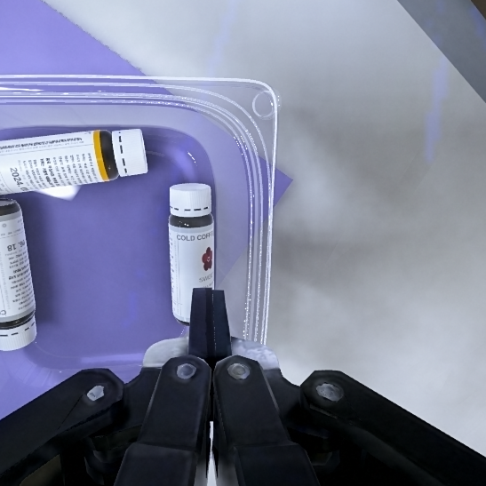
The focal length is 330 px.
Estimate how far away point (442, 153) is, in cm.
20.6
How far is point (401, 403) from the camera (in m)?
0.271
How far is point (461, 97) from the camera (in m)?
0.196
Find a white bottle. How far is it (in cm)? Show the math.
Position in the image: (200, 269)
Endpoints: (170, 270), (213, 269)
Size in pixels = √((213 - 170)² + (270 - 269)²) = 43 px
Actual size ≈ 2.4 cm
Distance from the camera = focal length · actual size / size in pixels = 330 · 2.4 / 43 = 18.4 cm
